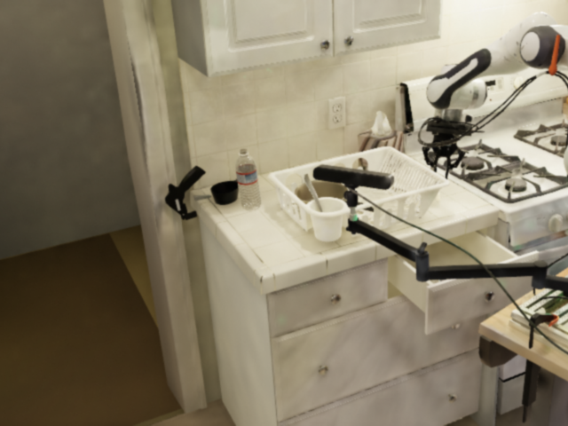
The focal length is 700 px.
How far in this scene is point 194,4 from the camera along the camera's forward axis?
1883 mm

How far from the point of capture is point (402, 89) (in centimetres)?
247.4

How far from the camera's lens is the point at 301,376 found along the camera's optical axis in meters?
2.057

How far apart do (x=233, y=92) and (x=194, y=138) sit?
0.196 metres

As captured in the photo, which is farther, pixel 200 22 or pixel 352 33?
pixel 352 33

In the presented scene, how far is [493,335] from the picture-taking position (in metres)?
1.636

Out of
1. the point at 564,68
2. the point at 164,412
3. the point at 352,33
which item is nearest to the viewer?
the point at 564,68

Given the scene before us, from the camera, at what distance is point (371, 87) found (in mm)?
2496

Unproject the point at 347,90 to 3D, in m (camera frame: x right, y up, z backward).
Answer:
(0.222, 0.430, -2.459)

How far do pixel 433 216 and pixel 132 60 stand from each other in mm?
1010

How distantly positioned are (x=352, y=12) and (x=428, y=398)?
4.151 feet

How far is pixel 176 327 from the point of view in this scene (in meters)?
2.547

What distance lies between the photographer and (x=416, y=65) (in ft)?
8.330

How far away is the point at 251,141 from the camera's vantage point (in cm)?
238.2

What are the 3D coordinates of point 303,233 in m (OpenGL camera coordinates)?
(0.056, -0.061, -2.048)

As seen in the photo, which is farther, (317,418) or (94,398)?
(94,398)

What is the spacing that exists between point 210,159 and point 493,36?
46.35 inches

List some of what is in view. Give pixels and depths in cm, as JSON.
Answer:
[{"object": "counter drawer", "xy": [311, 301], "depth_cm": 196.4}, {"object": "clear water bottle", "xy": [244, 181], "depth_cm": 214.4}, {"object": "stove grate", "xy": [526, 165], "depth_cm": 239.6}, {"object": "white dish rack", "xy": [331, 213], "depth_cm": 190.4}]
